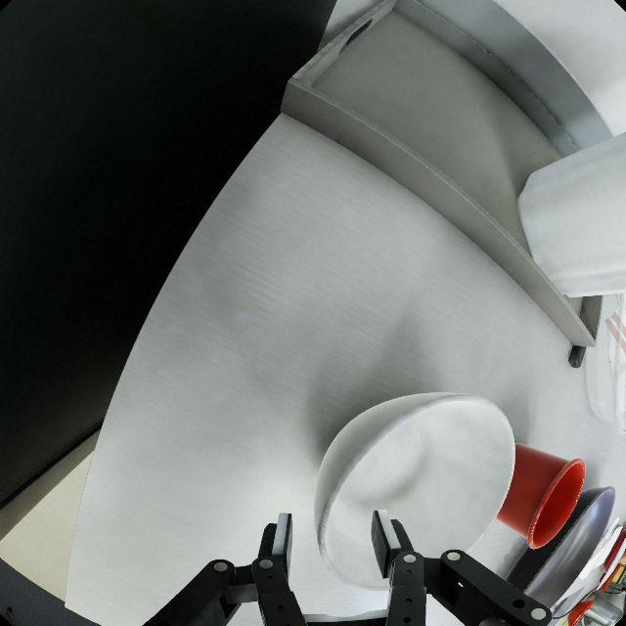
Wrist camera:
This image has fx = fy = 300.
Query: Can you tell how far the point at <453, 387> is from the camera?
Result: Approximately 219 millimeters.
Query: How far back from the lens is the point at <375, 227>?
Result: Approximately 206 millimeters.
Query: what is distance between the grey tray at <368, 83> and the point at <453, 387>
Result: Approximately 271 millimeters.
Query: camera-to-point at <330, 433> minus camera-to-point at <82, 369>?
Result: Approximately -44 millimeters.
